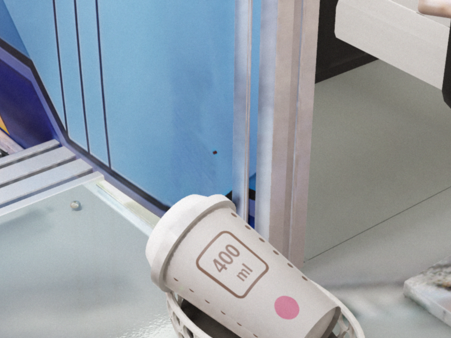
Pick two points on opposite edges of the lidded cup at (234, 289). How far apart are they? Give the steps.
Actual size ≈ 6.5 cm
Endpoints: (212, 317), (271, 244)
Size in the image = √((271 − 212)² + (317 − 244)²) = 94 px
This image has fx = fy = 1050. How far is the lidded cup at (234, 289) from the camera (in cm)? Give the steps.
Distance = focal length × actual size ÷ size in the image = 1050 × 6.5 ÷ 94 = 72.6 cm
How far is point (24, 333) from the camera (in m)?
0.821
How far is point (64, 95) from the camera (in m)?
1.013
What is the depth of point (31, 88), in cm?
106.5
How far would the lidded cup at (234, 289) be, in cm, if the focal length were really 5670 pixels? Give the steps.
Distance = focal length × actual size ÷ size in the image = 5670 × 6.5 ÷ 94 = 392.1 cm
